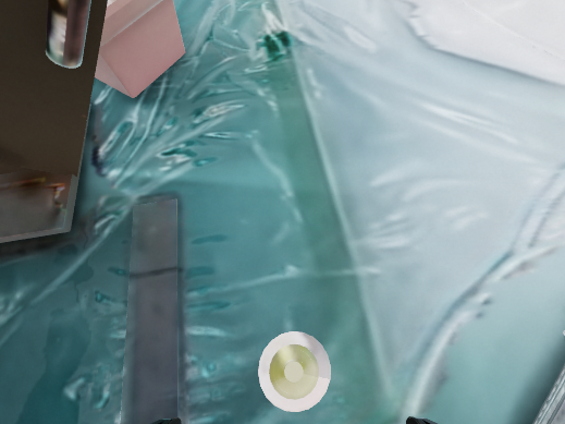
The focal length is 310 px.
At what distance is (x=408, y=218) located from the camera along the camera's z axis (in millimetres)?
259

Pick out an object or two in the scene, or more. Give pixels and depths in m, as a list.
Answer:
- ruler (147, 396): 0.209 m
- squeeze bottle (302, 375): 0.109 m

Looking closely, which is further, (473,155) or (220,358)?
(473,155)

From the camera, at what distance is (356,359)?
0.214 metres

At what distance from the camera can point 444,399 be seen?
200 mm

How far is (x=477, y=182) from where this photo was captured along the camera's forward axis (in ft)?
0.892

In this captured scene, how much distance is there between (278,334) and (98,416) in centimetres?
12.9

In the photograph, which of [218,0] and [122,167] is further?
[218,0]

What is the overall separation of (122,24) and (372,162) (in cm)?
24.3

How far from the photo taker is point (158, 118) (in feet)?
1.053

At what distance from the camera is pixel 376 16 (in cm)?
37.9

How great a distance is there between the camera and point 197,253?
255 mm

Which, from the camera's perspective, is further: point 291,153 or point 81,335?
point 291,153

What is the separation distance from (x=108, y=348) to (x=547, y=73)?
49.1cm

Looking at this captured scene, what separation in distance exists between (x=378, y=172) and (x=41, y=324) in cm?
29.5

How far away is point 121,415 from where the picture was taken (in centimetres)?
20.5

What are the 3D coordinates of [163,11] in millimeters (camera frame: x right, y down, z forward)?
(-111, -188, 305)

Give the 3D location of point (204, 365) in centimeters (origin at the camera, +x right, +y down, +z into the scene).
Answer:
(-5.5, 10.9, 21.7)
